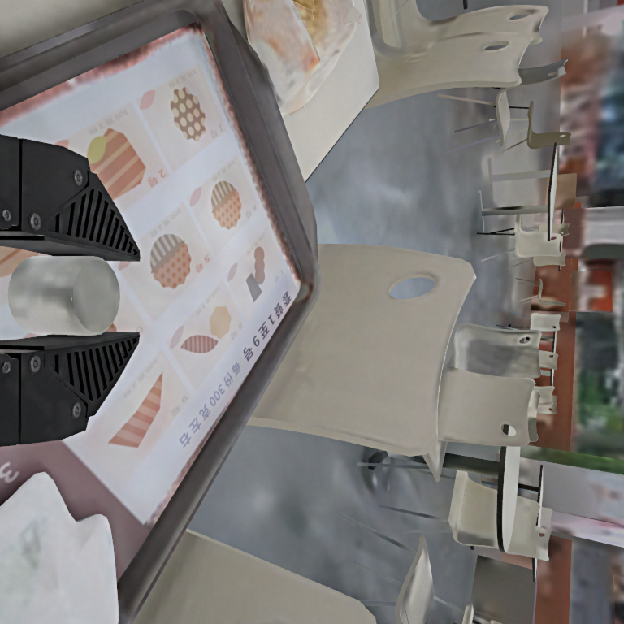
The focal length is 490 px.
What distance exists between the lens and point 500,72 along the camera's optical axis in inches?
48.06

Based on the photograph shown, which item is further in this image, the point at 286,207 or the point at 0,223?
the point at 286,207

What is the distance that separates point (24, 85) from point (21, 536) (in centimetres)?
23.1

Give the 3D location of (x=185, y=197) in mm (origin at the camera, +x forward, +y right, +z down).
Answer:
(360, -93, -85)

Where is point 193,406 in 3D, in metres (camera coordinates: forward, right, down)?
(0.375, -0.091, 0.073)

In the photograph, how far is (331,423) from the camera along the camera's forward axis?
0.595 m

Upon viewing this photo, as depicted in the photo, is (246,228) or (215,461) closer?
(215,461)

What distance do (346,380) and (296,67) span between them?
388 mm

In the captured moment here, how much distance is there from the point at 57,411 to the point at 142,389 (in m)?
0.190

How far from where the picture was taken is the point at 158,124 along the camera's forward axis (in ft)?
1.105

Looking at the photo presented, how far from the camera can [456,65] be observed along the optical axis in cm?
131.1

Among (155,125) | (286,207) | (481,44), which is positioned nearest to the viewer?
(155,125)

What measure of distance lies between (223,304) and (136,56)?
0.611 ft

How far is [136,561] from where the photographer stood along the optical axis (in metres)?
0.327

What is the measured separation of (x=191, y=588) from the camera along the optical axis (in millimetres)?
474

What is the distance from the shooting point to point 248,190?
43.0 centimetres

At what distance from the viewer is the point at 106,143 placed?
0.300 meters

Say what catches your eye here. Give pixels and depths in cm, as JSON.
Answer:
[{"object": "chair", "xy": [413, 67], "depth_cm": 139.2}, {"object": "dark gray serving tray", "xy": [126, 35], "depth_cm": 31.4}]
